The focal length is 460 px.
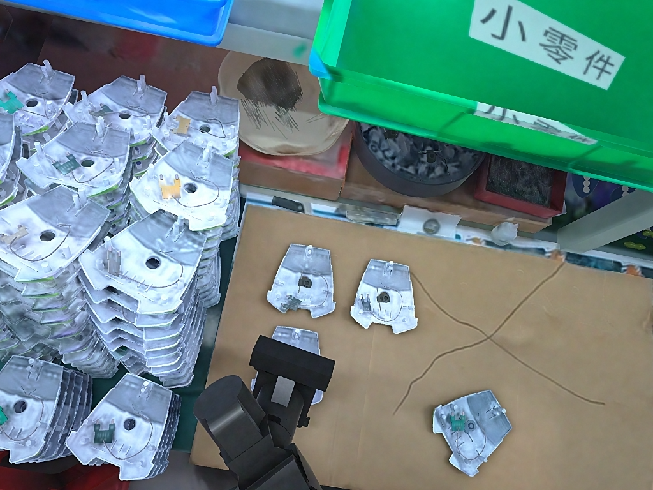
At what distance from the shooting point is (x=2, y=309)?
0.497 metres

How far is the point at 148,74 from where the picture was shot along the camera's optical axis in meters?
0.709

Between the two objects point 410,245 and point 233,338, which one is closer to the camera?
point 233,338

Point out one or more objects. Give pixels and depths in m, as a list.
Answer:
- dark round tub [372,168]: 0.723 m
- plastic shell [37,261]: 0.435 m

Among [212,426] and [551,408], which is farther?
[551,408]

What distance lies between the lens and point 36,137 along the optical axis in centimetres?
58.1

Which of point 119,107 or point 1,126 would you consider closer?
point 1,126

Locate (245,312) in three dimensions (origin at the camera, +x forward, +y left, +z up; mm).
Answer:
(715, 125, -103)

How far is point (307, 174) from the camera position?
2.298 ft

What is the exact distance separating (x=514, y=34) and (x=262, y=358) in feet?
1.370

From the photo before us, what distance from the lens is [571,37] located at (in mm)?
456

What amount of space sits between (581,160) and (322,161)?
0.378m

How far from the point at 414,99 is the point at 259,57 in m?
0.451

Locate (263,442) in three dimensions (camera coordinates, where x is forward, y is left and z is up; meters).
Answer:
(0.459, 0.063, -0.195)

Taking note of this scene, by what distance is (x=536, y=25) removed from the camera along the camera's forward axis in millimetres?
456

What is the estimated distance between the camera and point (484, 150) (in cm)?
41.5

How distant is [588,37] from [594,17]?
1.05 inches

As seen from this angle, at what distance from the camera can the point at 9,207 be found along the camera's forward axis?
45.3cm
